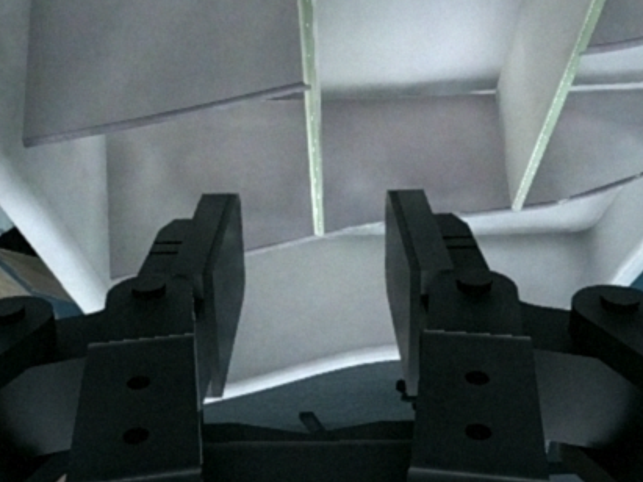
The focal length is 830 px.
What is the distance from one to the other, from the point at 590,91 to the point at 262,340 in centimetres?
12.6

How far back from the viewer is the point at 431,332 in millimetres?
96

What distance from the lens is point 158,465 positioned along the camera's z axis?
0.08 metres

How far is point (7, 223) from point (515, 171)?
582 millimetres

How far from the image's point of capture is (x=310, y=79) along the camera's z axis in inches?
5.39

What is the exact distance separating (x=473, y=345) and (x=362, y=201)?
104 mm

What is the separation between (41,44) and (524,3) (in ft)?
0.32

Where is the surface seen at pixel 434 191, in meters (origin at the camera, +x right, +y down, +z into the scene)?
(0.026, -0.012, 0.195)

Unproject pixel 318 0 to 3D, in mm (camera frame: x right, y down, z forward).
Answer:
(-1, -51, 175)

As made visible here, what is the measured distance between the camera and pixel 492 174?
197 millimetres

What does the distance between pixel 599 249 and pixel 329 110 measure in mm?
117

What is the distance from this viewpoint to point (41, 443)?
4.49 inches

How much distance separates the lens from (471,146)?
0.20 m

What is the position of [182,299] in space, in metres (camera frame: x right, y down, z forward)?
(-0.019, 0.008, 0.115)

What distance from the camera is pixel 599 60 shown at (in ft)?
0.66

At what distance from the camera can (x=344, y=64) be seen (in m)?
0.20

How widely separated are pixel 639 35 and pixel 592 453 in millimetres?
71

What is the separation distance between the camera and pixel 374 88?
8.09 inches
